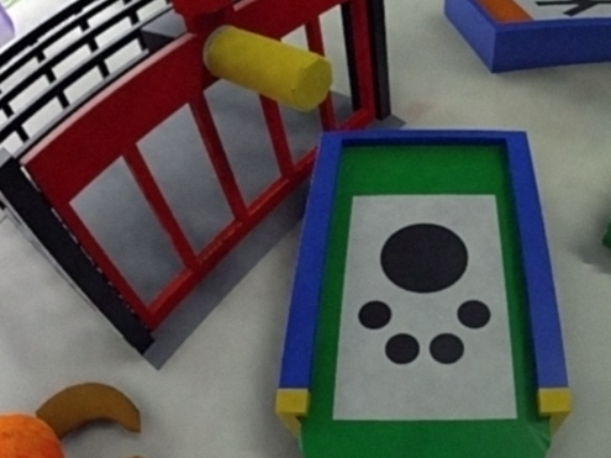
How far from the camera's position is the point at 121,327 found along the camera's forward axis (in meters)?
0.151

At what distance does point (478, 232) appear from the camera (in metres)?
0.145

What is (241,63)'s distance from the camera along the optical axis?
0.129 metres

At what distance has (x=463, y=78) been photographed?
23.2 centimetres

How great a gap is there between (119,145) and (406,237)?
0.275ft

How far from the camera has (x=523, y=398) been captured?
0.110 m

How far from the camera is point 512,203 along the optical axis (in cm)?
15.0

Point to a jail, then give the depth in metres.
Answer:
(235, 167), 0.211 metres

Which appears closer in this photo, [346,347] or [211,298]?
[346,347]

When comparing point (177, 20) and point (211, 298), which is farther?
point (211, 298)

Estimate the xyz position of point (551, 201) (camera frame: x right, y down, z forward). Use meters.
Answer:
(0.088, -0.012, 0.174)

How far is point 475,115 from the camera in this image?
0.212 meters

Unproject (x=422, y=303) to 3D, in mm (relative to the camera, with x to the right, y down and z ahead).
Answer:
(31, 19, 133)

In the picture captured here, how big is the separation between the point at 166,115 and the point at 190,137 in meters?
0.097

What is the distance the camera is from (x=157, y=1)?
0.375 meters

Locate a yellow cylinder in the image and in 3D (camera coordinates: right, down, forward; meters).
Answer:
(278, 69), at (-0.008, -0.038, 0.122)

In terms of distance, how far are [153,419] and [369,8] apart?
15.5 centimetres

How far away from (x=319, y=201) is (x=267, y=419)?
2.59 inches
